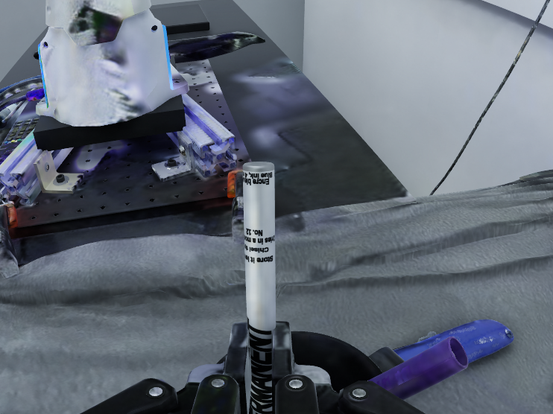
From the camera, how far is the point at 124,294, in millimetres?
About 344 millimetres.
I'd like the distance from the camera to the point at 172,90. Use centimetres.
About 49.0 centimetres.
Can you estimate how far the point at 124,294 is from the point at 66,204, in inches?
About 5.9 inches.
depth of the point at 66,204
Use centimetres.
About 43.5 centimetres.
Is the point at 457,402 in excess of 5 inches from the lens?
Yes.
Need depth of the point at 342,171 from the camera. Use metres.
About 0.506 metres.
